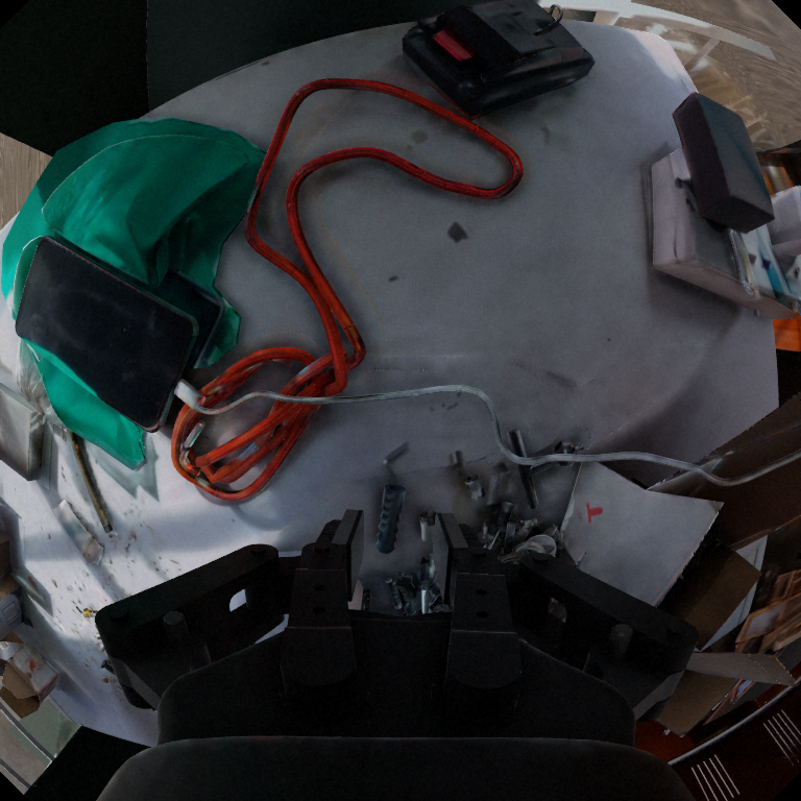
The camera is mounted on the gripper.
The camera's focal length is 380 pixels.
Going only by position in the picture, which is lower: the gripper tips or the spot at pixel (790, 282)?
the gripper tips
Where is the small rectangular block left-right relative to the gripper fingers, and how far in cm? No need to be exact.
left 26 centimeters
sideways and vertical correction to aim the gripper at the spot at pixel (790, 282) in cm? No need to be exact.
right 28 centimeters, then up 14 centimeters
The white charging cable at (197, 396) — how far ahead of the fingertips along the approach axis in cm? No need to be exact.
5 centimeters
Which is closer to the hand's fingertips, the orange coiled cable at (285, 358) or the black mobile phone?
the orange coiled cable
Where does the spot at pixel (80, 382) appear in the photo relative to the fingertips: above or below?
above
